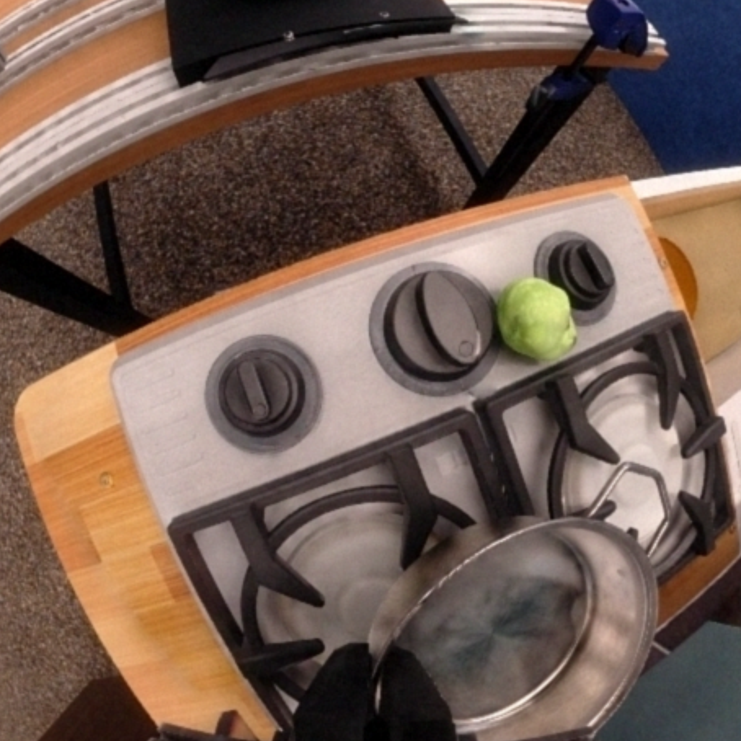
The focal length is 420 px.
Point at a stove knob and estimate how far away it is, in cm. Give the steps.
Location: (451, 346)
Edge pixels: (439, 269), (439, 381)
Size in pixels = 381 - 269 = 112 px
Actual size ≈ 4.5 cm
Depth = focal length × actual size / size in pixels = 420 × 4.5 / 112 = 16.9 cm
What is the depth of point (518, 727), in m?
0.113
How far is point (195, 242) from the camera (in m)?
0.701
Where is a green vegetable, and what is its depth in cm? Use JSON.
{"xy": [541, 312], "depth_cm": 15.2}
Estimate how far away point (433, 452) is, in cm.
17.5
